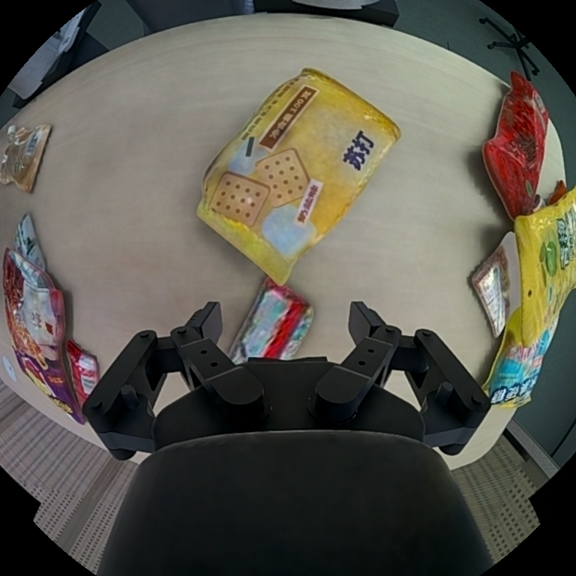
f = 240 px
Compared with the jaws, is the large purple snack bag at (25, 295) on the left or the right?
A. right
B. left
B. left
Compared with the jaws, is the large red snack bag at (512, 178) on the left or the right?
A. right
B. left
A. right
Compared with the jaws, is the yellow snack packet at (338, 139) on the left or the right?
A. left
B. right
B. right
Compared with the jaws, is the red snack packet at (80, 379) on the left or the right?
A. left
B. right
A. left
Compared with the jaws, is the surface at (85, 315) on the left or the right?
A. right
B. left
B. left
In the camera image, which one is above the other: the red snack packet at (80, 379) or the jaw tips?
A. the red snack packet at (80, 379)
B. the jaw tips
B. the jaw tips
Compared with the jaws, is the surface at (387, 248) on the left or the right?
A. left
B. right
B. right
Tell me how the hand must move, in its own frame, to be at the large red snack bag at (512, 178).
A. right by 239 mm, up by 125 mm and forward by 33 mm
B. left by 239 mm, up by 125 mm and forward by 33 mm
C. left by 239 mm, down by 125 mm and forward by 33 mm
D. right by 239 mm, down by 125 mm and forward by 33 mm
A. right by 239 mm, up by 125 mm and forward by 33 mm
